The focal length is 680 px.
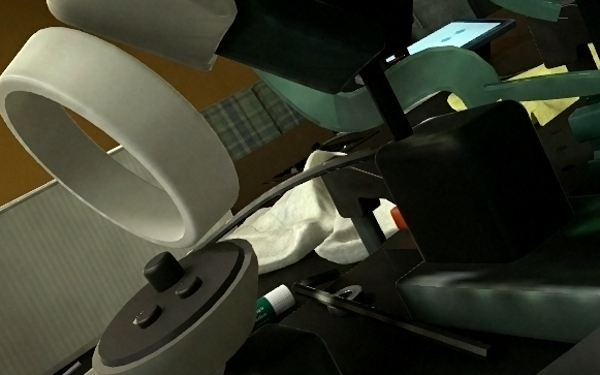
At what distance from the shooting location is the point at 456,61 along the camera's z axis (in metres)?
0.279

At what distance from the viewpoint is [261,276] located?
64.6cm

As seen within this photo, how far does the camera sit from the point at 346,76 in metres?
0.241

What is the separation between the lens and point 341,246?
1.747 ft

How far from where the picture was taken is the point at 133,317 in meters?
0.221

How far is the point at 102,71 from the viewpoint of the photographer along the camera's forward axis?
19.5 cm

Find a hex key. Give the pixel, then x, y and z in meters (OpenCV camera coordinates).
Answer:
(450,337), at (0.052, 0.051, 0.233)

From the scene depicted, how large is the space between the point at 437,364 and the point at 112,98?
139 millimetres

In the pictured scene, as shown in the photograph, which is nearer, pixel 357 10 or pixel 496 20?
pixel 357 10

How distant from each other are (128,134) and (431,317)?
0.128 metres

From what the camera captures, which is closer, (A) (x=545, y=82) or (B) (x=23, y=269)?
(A) (x=545, y=82)

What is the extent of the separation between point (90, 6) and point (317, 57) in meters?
0.074

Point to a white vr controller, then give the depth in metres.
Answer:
(187,144), 0.201 metres

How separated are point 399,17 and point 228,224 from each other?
5.56 inches

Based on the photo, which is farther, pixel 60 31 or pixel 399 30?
pixel 399 30

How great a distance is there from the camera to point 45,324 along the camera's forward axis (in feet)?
2.153

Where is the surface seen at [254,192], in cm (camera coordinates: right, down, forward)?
(-7.5, 0.9, 112.4)

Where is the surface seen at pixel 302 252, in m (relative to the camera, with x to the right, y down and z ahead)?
(0.002, 0.060, 0.628)

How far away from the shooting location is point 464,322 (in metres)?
0.233
